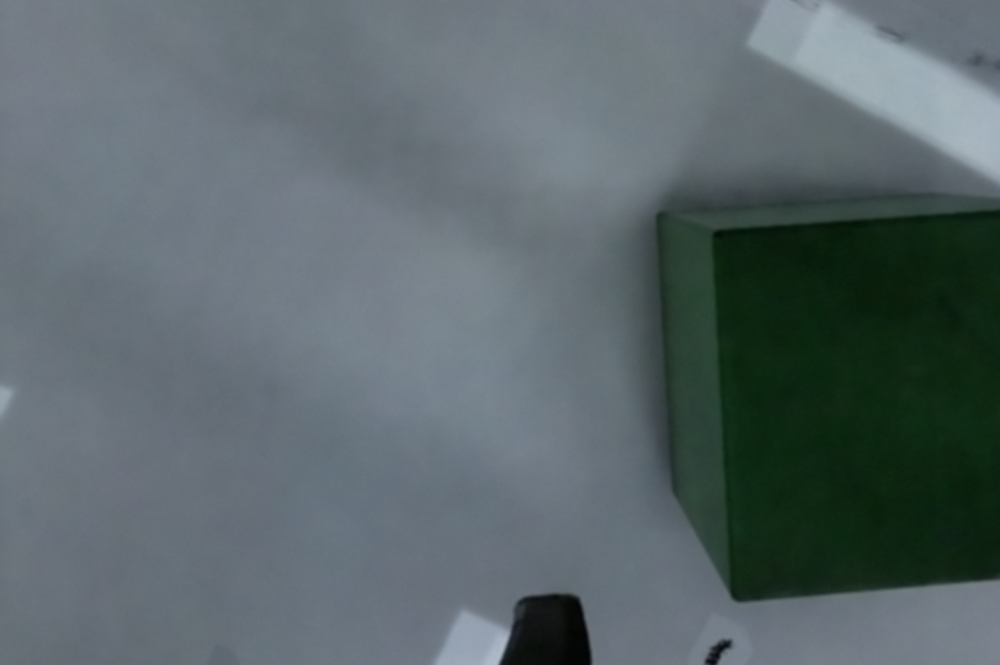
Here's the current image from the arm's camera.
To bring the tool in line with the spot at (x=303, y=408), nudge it left.
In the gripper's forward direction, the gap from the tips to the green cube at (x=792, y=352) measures 0.03 m.
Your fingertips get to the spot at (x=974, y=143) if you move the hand 0.04 m to the right, 0.04 m up and 0.09 m forward.
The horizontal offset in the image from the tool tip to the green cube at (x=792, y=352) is 0.01 m to the left.
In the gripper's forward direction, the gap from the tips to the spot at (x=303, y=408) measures 0.08 m.
